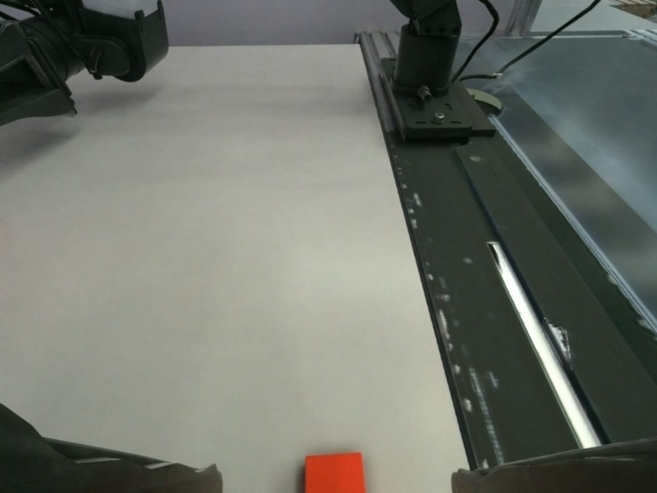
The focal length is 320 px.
1. Determine, in the wrist camera frame, whether the TCP must shift up or down to point straight at the point at column 20, row 195. Return JSON.
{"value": "up"}
2. Using the camera on my hand, how far up or down is the point at column 179, row 275 from where I point? (in millimeters) Return JSON. Count down as positive.
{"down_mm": -17}
3. The point at column 612, row 279 closer than 140 millimetres to the fingertips? Return JSON.
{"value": false}
4. Project the fingertip-to-point at column 20, row 195 vector onto the approach axis: how long is it? (in millimeters) Return JSON.
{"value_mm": 217}
5. How far does the hand have to reach forward to get level with the point at column 179, row 275? (in millimeters) Return JSON.
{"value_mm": 152}
6. Relative to the TCP, is the point at column 179, row 275 off to the right? Return JSON.
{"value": false}
